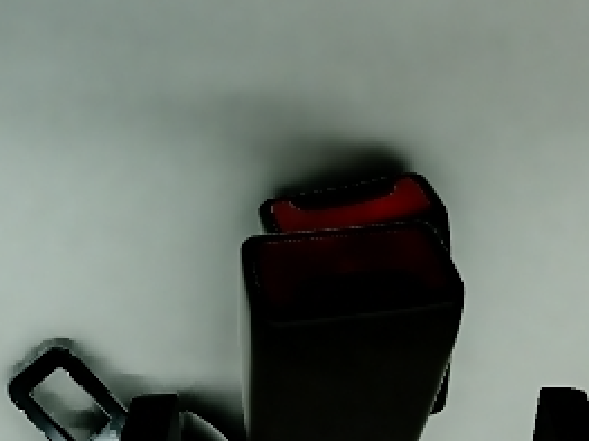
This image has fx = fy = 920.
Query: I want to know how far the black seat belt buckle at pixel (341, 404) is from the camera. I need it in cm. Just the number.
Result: 22.3
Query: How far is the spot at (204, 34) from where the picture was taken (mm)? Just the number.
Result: 249
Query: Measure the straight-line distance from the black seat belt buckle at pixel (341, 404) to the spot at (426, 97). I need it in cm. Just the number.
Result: 9.5
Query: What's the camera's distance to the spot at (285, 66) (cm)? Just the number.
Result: 25.6
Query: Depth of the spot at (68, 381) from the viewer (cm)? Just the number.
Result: 27.8
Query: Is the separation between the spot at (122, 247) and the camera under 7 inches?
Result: No.
